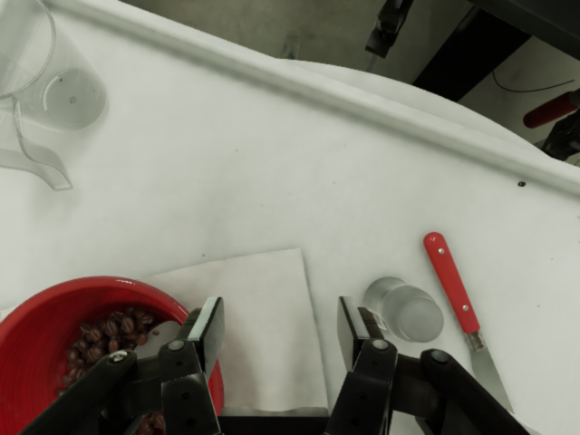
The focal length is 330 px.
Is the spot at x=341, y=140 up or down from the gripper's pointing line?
Up.
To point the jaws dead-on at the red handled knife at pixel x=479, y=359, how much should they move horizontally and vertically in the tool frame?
16.0 cm right, 9.2 cm down.
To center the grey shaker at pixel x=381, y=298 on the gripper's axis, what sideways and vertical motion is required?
7.2 cm right, 3.1 cm down.
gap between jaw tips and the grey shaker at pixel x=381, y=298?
About 10.9 cm.
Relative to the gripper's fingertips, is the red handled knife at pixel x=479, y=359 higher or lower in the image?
Lower.
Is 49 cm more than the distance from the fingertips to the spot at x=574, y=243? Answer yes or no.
Yes.
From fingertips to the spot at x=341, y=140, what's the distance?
About 17.7 cm.
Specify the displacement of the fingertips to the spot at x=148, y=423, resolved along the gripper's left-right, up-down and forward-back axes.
10.1 cm left, 12.2 cm down, 5.4 cm forward.
